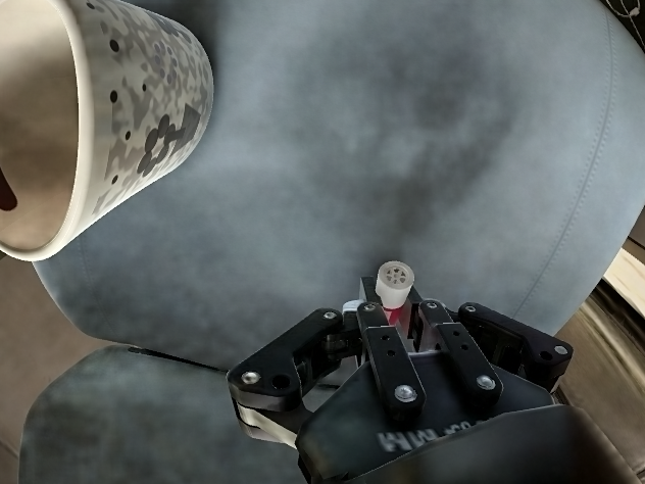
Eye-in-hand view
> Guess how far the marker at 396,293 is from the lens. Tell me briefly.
Roughly 5.1 inches.
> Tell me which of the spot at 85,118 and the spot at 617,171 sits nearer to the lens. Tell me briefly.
That would be the spot at 85,118.
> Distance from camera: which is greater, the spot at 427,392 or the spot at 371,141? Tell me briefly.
The spot at 371,141.
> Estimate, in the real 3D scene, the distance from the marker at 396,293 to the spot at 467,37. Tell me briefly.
Close to 5.7 inches.
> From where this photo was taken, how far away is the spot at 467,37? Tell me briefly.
It's roughly 4.3 inches from the lens.
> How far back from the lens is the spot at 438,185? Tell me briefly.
It's roughly 5.9 inches from the lens.
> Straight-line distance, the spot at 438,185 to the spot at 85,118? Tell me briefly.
approx 6.4 inches
